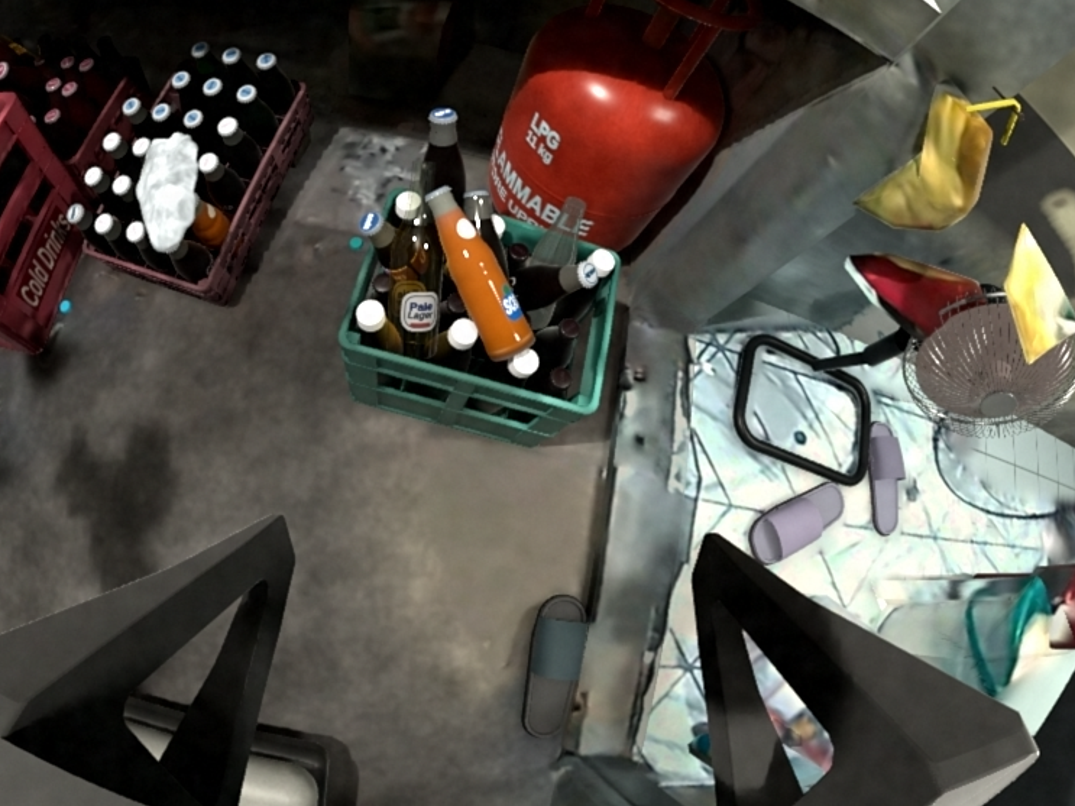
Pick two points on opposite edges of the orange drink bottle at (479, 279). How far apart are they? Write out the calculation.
Real span ≈ 19.1 cm
Edge pixels: (438, 195), (516, 355)
Span in pixels = √((516 − 438)² + (355 − 195)²) = 178 px
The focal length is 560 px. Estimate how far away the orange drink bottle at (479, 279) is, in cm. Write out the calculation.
Distance from the camera = focal length × real span / span in pixels = 560 × 19.1 / 178 = 60.1 cm
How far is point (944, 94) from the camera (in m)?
0.333
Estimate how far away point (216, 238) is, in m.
0.741
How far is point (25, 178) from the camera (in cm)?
58.7
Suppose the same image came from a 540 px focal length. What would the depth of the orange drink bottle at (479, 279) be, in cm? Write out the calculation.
Distance from the camera = focal length × real span / span in pixels = 540 × 19.1 / 178 = 57.9 cm
